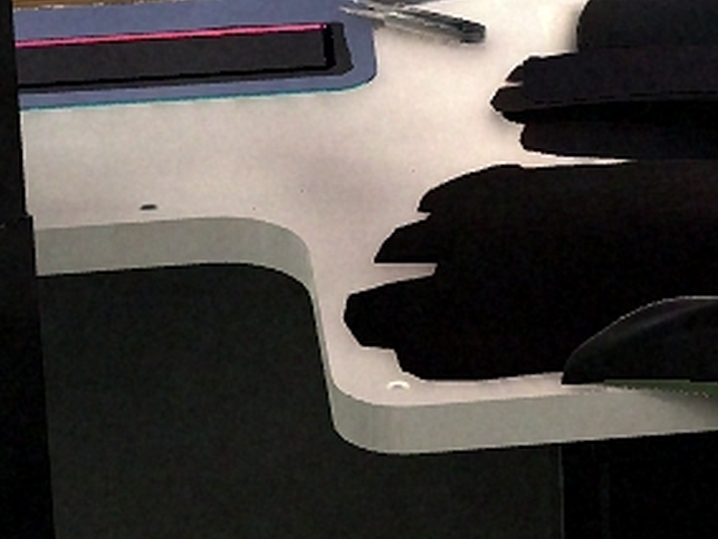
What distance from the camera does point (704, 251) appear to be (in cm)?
435.8

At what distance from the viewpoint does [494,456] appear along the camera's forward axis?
5.167 meters

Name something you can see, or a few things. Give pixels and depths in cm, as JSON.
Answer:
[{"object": "metal snips", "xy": [441, 21], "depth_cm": 469.8}]

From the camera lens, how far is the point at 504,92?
15.076 ft

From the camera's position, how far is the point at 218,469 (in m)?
5.152

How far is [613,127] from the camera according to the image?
179.41 inches

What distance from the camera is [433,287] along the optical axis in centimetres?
435.5

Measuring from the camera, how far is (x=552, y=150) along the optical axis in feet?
14.868

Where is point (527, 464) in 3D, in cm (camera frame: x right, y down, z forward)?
(12.1, 14.0, 517.2)

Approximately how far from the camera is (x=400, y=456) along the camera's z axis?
16.930 ft
